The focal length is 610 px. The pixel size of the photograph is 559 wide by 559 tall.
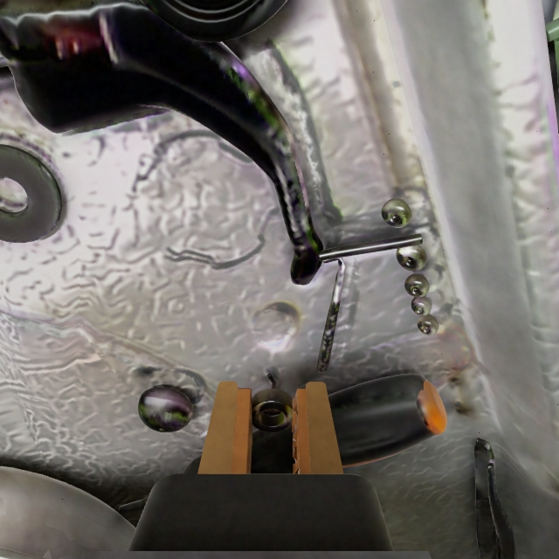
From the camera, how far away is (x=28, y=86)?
0.384 ft

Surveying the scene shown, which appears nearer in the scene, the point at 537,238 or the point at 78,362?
the point at 537,238

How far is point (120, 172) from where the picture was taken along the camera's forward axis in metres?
0.137

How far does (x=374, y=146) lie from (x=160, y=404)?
89 mm

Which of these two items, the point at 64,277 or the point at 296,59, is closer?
the point at 296,59

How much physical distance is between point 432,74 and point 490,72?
0.55 inches

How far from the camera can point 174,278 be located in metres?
0.153

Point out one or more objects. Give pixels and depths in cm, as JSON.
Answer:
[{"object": "orange black screwdriver", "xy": [366, 423], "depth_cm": 15.9}, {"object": "shiny dark ball", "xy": [162, 404], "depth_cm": 16.8}, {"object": "dark grey washer", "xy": [44, 199], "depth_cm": 13.7}, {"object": "metal tweezers", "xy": [488, 504], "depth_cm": 20.1}]

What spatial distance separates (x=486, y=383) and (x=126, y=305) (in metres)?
0.099

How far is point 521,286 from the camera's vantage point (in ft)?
0.419

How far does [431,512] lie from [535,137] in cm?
14.6

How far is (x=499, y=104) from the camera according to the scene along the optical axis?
0.104m

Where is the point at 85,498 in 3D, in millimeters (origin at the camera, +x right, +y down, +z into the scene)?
(-58, 65, 184)

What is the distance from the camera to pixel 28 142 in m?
0.133

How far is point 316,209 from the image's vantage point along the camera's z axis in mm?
142

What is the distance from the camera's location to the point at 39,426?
0.602 ft

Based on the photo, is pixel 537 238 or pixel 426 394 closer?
pixel 537 238

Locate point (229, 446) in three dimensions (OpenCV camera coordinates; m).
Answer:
(-0.010, 0.033, 0.121)
